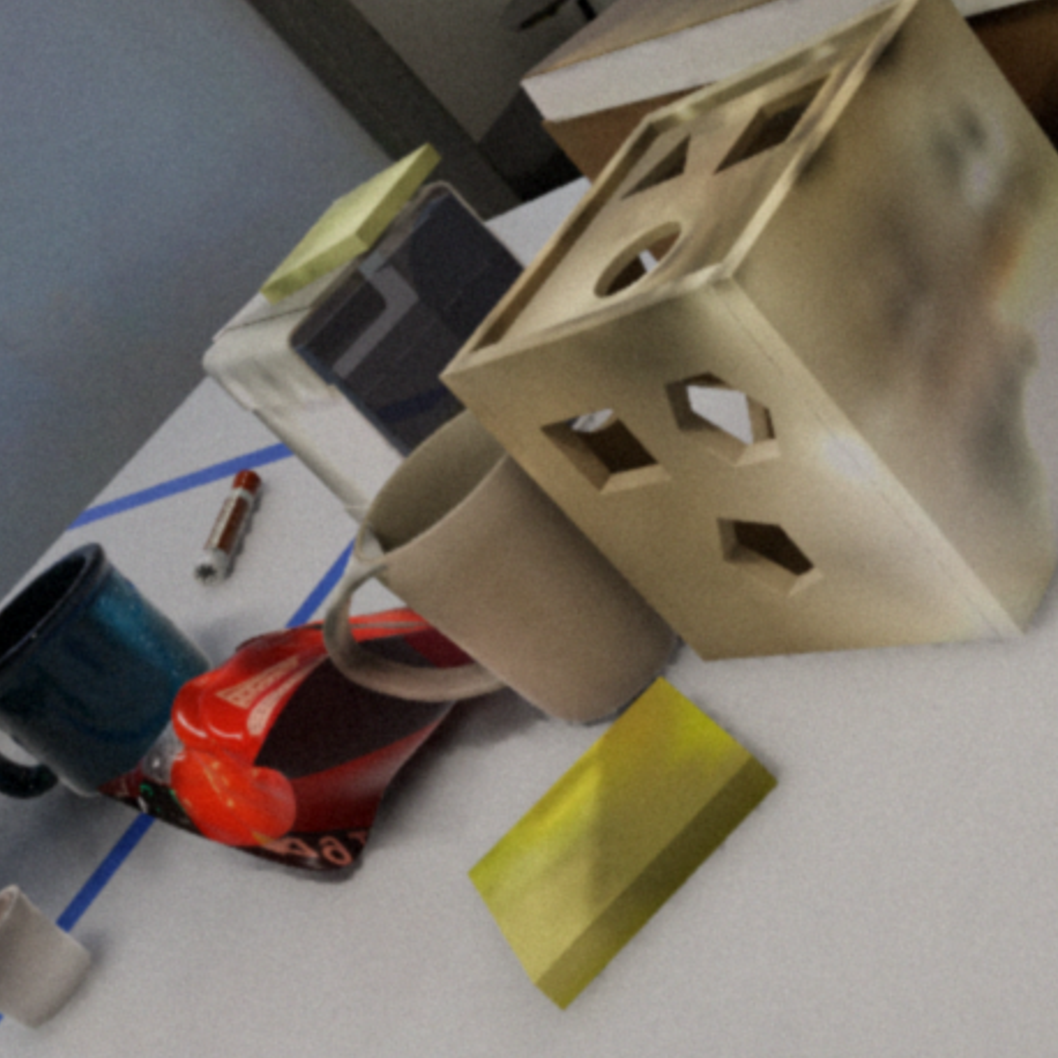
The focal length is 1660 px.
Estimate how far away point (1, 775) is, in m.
0.889
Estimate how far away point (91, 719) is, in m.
0.839
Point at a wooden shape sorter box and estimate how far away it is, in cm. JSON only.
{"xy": [996, 340], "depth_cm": 48.9}
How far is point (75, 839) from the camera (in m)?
0.841
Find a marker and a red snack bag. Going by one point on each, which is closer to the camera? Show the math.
Marker: pixel (239, 500), depth: about 107.8 cm
Red snack bag: pixel (317, 781), depth: about 60.2 cm
Compare the depths: 60.2 < 107.8
Answer: red snack bag
